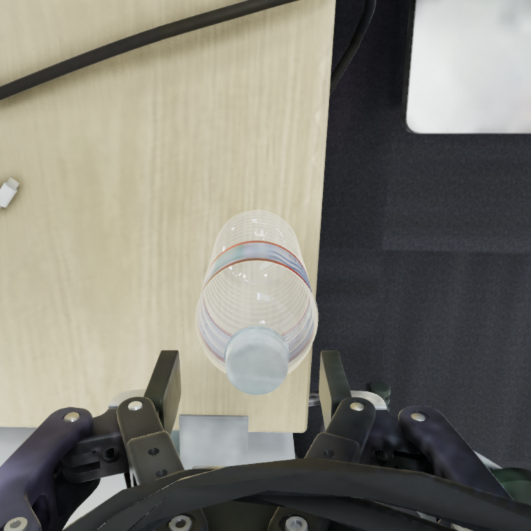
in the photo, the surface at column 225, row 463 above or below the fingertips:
Below.
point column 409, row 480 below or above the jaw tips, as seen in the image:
Below.
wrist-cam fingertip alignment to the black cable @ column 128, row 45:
Left: 0.08 m, then up: 0.14 m.
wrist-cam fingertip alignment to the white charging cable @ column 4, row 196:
Left: 0.18 m, then up: 0.04 m.
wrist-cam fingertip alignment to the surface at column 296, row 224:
Right: 0.03 m, then up: 0.01 m.
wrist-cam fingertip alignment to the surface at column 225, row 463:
Left: 0.03 m, then down: 0.20 m.
